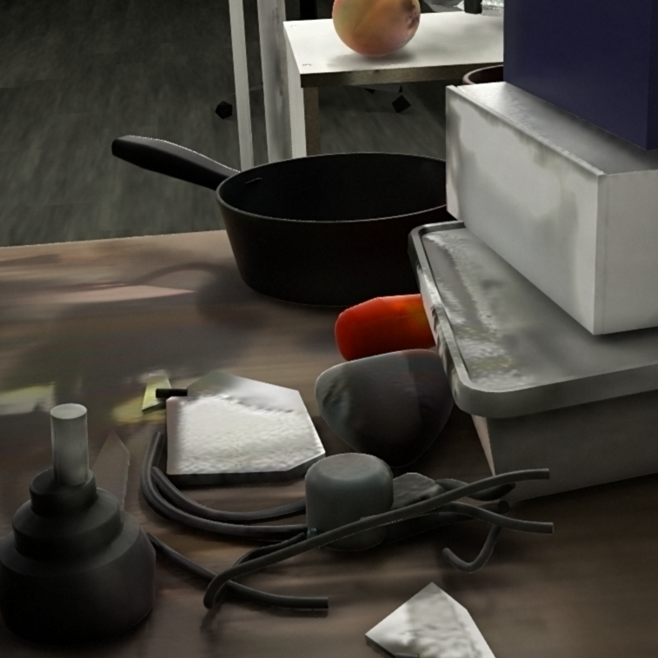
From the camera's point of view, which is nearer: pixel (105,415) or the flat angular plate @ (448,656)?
Pixel (105,415) and the flat angular plate @ (448,656) differ in depth, and the closer of them is the flat angular plate @ (448,656).

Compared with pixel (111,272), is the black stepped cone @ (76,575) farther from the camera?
No

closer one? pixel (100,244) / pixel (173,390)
Of the two, pixel (100,244) and pixel (173,390), the one nearest the camera is pixel (173,390).

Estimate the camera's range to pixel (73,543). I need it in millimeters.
Pixel (73,543) sits 579 millimetres from the camera.

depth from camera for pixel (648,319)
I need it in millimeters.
Looking through the camera, pixel (648,319) is about 693 millimetres away.

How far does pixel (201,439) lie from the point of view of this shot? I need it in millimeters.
The camera is separated from pixel (201,439) by 751 millimetres.

